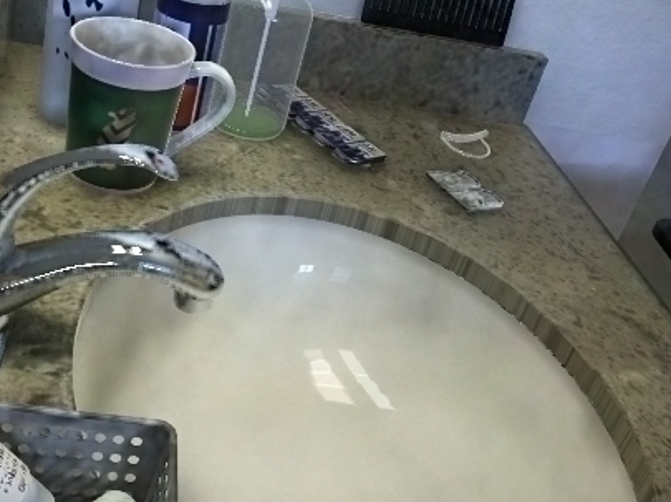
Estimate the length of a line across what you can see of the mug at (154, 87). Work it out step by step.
True span ≈ 12.3 cm
Edges: (69, 83), (235, 91)
Span in the image = √((235 − 69)² + (91 − 83)²) = 166 px
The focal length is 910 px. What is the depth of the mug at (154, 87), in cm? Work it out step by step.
Distance from the camera = focal length × true span / span in the image = 910 × 12.3 / 166 = 67.4 cm
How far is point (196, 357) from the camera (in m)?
0.725
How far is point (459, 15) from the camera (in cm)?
91.0
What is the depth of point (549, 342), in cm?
64.9
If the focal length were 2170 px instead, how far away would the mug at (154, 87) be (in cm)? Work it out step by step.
Distance from the camera = focal length × true span / span in the image = 2170 × 12.3 / 166 = 160.8 cm
